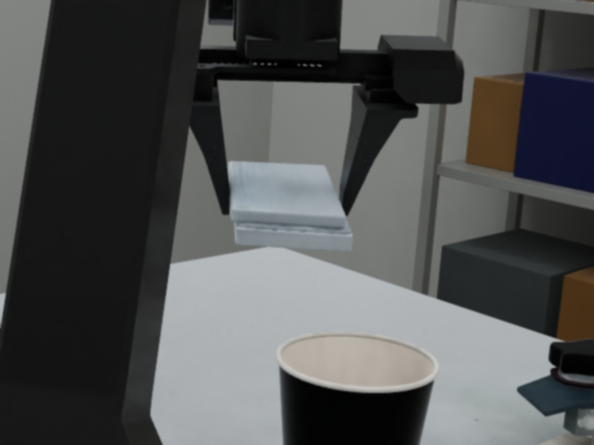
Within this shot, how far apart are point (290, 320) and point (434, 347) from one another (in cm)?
12.5

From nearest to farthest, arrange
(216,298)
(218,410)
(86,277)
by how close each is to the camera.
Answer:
(86,277) < (218,410) < (216,298)

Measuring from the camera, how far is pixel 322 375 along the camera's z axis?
2.233ft

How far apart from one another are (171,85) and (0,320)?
2.153ft

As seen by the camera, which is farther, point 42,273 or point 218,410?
point 218,410

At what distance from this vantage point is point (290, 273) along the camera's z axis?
1148 mm

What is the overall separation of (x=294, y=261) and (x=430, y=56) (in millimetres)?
574

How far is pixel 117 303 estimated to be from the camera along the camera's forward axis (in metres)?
0.333

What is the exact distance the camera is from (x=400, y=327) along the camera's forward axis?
1.011 meters

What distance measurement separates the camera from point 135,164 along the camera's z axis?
338 millimetres

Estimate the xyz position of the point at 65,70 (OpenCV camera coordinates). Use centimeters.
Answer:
(-6.7, -4.4, 34.5)

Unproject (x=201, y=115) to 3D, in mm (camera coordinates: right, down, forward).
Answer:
(-50, -57, 632)

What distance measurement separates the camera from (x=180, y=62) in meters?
0.353

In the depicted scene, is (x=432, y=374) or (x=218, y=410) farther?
(x=218, y=410)

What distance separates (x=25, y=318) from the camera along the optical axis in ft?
1.102

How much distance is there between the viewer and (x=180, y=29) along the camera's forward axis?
0.349m

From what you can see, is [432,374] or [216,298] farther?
[216,298]

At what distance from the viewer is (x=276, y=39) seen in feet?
2.047

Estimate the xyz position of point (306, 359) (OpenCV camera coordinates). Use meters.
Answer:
(0.005, 0.077, 0.673)

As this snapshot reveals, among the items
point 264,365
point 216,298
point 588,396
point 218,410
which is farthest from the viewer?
point 216,298

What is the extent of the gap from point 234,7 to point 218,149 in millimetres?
82

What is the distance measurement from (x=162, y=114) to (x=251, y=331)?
0.645m

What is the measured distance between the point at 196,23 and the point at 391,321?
684 mm
